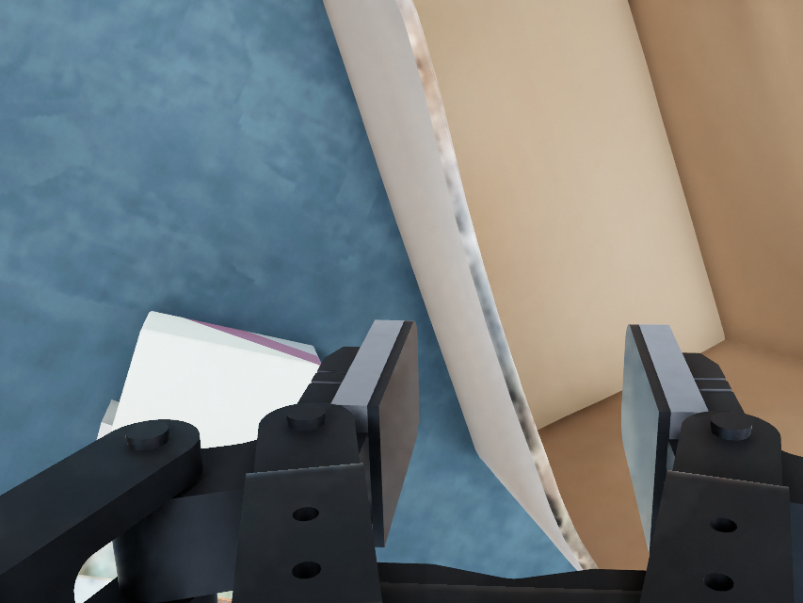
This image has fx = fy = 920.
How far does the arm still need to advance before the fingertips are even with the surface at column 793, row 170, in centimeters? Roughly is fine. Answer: Around 17 centimeters.
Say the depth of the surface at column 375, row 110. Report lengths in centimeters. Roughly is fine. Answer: Around 31 centimeters.
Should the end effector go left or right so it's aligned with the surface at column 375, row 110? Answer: Left.
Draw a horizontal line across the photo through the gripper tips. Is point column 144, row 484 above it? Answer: No.
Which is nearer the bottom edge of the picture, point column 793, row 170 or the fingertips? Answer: The fingertips.
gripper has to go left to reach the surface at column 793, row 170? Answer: No.
